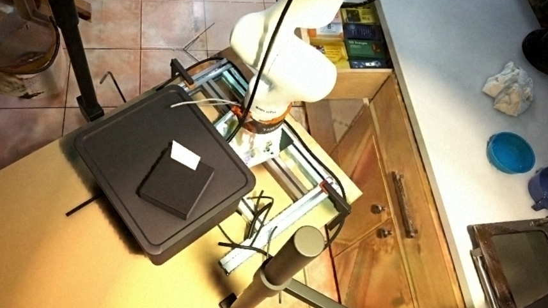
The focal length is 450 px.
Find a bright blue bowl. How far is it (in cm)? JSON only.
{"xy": [515, 152], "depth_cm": 121.3}
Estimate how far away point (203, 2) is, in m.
2.567
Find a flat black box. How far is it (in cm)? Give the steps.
Location: (180, 173)
Opposite edges: (160, 208), (194, 153)
Apparent size = √((194 - 160)² + (208 - 153)²) = 65 px
Real size ≈ 14.1 cm
Distance from the camera = focal length · real size / apparent size = 450 · 14.1 / 65 = 97.6 cm
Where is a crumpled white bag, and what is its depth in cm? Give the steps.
Location: (513, 92)
Opposite edges: (496, 74), (526, 108)
Apparent size = √((526 - 496)² + (108 - 74)²) = 45 px
Real size ≈ 12.3 cm
Distance from the camera = focal length · real size / apparent size = 450 · 12.3 / 45 = 123.0 cm
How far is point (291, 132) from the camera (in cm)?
135.5
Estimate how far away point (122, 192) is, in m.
1.002
